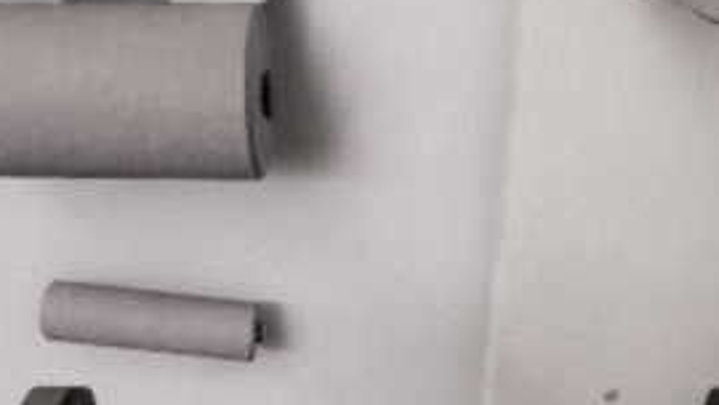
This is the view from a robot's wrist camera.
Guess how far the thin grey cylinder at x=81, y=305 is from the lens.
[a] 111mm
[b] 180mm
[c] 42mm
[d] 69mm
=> b
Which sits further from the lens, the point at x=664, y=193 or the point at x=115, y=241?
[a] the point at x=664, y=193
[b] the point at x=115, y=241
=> b
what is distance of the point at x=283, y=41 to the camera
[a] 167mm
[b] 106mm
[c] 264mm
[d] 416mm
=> a
